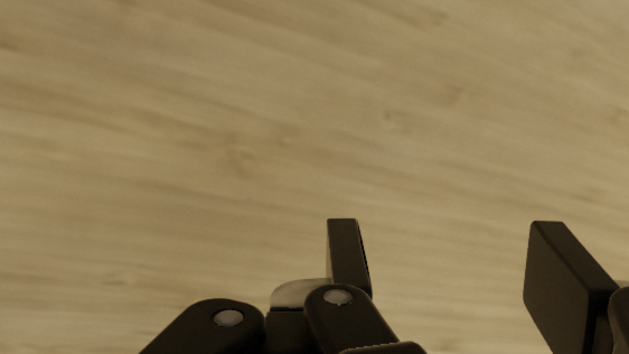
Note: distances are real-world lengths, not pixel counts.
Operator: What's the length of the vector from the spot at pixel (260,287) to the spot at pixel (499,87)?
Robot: 126mm
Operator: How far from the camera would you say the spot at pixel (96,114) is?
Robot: 218mm
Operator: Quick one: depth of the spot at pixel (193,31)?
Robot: 221mm
